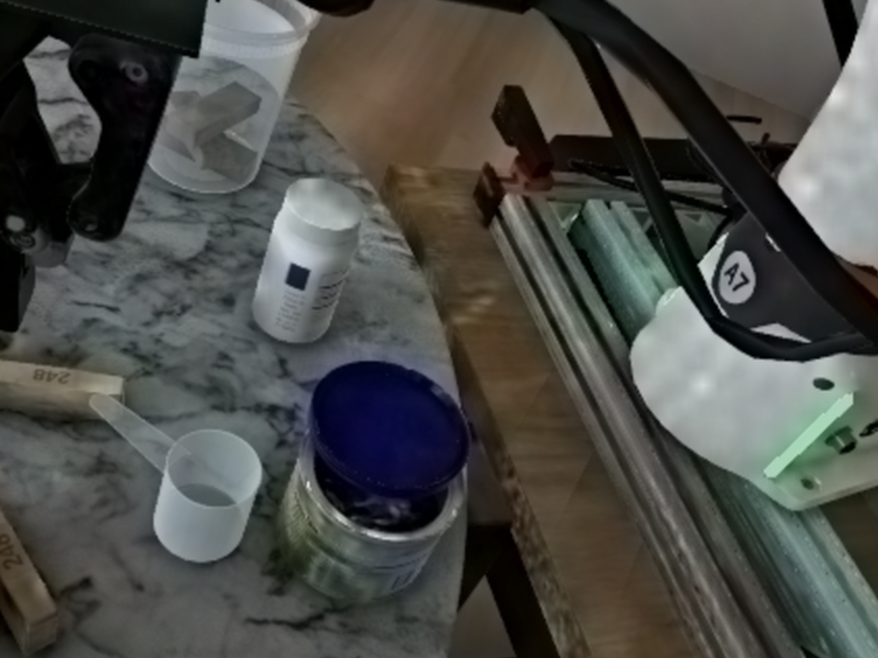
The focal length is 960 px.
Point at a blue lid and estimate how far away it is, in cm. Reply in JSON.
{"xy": [351, 426], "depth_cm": 48.8}
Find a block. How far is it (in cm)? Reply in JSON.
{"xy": [75, 395], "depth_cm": 50.8}
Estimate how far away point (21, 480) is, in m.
0.488
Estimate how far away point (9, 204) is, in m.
0.240
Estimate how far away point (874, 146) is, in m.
0.483
